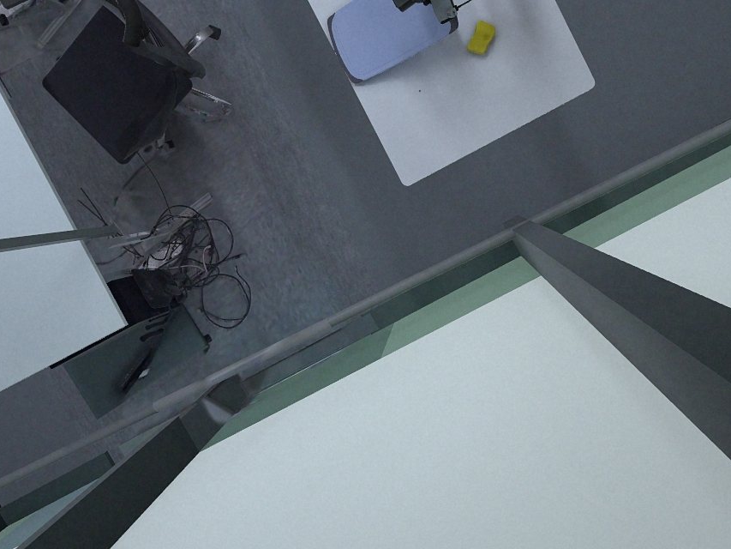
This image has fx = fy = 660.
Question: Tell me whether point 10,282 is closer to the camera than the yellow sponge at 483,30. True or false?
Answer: false

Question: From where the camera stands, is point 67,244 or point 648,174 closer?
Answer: point 67,244

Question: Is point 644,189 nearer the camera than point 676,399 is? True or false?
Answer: false

